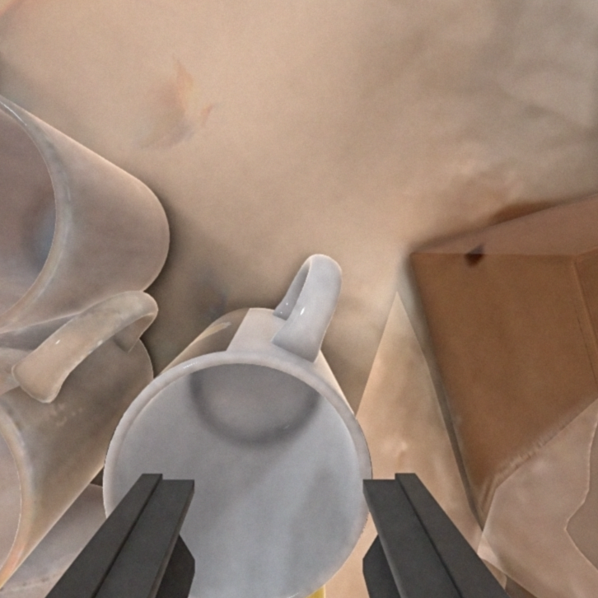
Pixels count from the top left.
Which one is less deep in the scene, pixel x=30, y=463 or pixel x=15, y=262? Answer in a sentence.
Answer:
It's pixel x=30, y=463.
Of pixel x=171, y=442 and pixel x=139, y=489, which sits deeper in the scene? Tell me briefly.
Answer:
pixel x=171, y=442
So how far away from us is pixel x=92, y=473 in this picture? A rough figure will do. Answer in a sentence.
Answer:
It's about 13 cm away.
Check which of pixel x=483, y=290 and pixel x=170, y=501 is farther from the camera. Answer in a sentence.
Answer:
That's pixel x=483, y=290.
Between pixel x=15, y=262 and pixel x=92, y=473, how far is it? A rough figure will do. Answer in a sentence.
Answer:
I get 11 cm.
